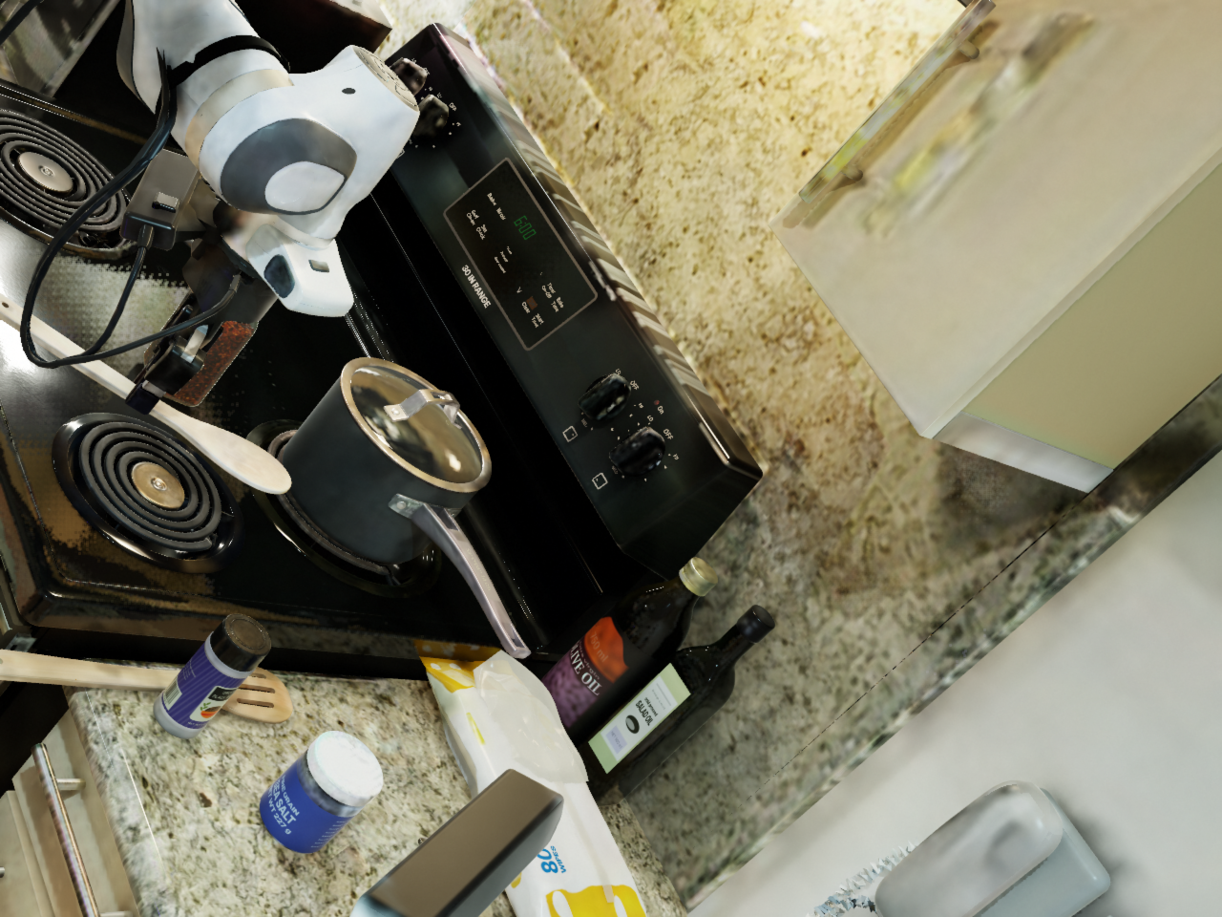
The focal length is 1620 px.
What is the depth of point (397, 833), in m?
1.414
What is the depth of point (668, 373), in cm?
164.5
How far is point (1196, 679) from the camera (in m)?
1.351
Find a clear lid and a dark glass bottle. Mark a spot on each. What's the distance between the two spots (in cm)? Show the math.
Clear lid: at (389, 401), depth ~ 154.6 cm
Dark glass bottle: at (661, 693), depth ~ 158.7 cm
Difference across the image ~ 38.7 cm
Depth difference = 158.7 - 154.6 = 4.1 cm
Distance = sqrt(difference across the image**2 + depth difference**2) = sqrt(38.7**2 + 4.1**2) = 38.9 cm
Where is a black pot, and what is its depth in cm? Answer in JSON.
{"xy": [379, 499], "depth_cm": 151.5}
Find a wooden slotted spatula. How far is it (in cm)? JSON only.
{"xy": [82, 676], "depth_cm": 128.5}
